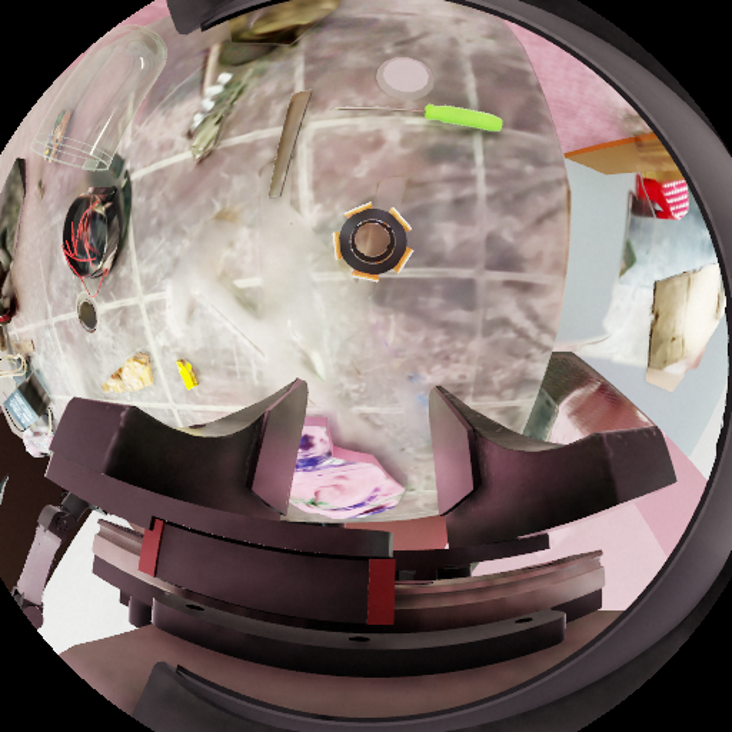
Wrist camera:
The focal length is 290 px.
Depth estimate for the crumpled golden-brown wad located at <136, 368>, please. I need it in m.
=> 0.272 meters.
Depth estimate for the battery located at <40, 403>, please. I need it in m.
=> 0.296 meters.
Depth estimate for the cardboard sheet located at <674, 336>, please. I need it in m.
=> 0.973 meters.
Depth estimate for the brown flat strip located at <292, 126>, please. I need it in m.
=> 0.180 meters.
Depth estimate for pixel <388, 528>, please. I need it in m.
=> 1.642 meters.
